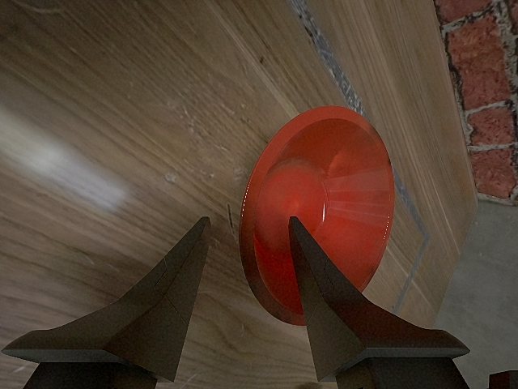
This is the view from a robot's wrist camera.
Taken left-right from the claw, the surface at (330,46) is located 83 millimeters right.
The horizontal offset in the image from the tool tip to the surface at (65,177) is 108 millimeters left.
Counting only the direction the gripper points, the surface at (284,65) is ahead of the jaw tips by 132 millimeters.
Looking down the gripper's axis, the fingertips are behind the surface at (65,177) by 11 millimeters.
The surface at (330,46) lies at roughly 202 millimeters from the camera.
